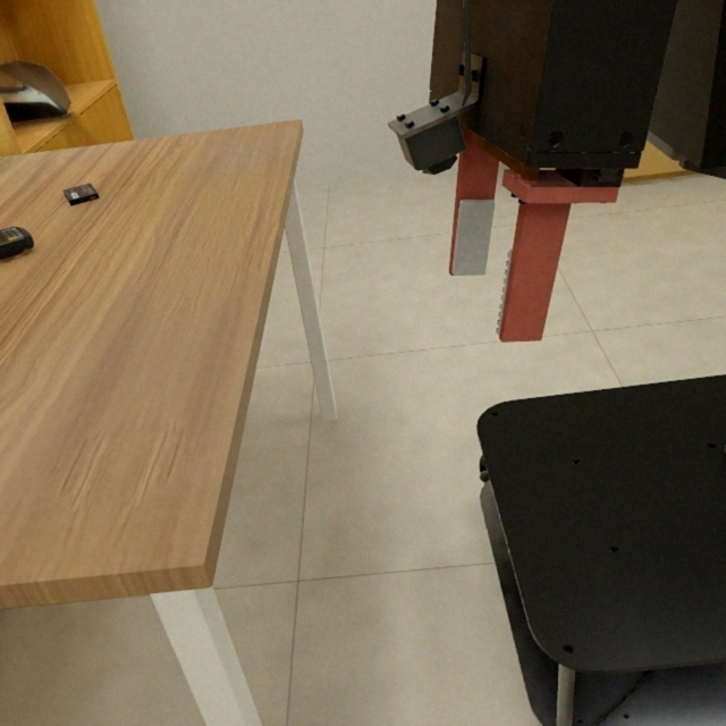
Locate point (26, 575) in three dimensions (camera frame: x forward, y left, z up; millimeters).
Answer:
(532, 247, -156)

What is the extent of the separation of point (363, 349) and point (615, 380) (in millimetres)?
707

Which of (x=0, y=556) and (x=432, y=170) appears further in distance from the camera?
(x=0, y=556)

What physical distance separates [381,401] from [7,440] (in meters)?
1.295

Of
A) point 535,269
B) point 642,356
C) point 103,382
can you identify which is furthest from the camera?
point 642,356

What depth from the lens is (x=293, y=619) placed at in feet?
4.496

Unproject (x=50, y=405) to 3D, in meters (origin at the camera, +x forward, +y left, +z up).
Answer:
(0.719, 0.310, -0.042)

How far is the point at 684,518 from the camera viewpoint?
3.451 ft

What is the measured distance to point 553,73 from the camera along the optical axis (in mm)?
243

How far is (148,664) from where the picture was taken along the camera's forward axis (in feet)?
4.359

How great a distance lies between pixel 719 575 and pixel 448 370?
1.090 meters

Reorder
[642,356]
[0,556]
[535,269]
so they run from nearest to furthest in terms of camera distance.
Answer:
[535,269]
[0,556]
[642,356]

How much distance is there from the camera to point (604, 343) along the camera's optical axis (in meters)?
2.012

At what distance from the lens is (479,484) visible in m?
1.610

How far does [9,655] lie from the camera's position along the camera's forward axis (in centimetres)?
138.3

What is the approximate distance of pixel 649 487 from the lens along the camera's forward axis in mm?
1112

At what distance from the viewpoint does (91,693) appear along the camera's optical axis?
1.292 metres

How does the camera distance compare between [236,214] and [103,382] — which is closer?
[103,382]

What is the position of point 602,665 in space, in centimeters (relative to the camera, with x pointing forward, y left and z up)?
(87.9, -29.1, -36.6)

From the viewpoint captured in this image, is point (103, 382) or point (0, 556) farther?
point (103, 382)

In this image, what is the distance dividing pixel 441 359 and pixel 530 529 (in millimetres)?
1008

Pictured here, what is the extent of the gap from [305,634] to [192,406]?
0.801 meters

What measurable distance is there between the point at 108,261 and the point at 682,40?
74.8cm
